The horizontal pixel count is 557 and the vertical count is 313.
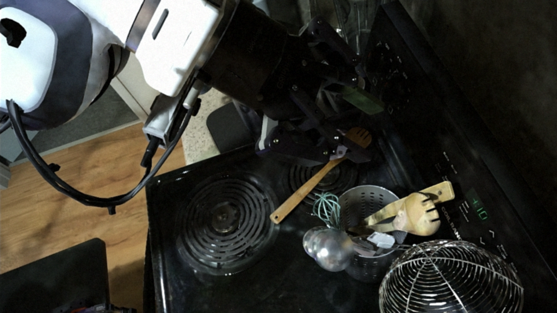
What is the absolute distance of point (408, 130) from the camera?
676 mm

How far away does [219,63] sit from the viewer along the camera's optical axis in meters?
0.291

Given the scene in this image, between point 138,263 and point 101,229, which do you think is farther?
point 101,229

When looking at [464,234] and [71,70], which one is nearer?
[71,70]

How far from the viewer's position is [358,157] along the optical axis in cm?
36.3

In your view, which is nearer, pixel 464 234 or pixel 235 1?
pixel 235 1

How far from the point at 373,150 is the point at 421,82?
0.289 metres

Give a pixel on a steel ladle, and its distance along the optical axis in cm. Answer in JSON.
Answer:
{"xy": [339, 243], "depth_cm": 56.8}

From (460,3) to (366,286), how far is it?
1.706 ft

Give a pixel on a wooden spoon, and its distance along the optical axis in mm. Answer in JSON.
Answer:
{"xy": [302, 191], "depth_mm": 848}

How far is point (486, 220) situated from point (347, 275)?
307mm

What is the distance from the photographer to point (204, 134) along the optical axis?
1053 mm

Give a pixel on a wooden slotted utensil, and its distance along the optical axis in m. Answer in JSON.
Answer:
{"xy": [416, 210], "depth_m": 0.544}

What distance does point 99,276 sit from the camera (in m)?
1.002

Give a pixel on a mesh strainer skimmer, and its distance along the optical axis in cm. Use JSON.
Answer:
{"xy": [466, 245], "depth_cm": 46.2}

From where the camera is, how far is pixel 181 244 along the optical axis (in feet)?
2.805

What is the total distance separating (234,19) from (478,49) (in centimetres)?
49.5

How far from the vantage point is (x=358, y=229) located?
0.753 metres

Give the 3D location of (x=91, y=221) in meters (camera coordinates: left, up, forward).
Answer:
(0.956, -0.332, 2.011)

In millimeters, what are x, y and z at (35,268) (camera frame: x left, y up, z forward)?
(650, -300, 1050)

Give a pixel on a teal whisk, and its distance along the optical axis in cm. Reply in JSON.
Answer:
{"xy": [338, 206], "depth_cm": 60.0}

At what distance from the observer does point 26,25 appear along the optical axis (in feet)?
0.802
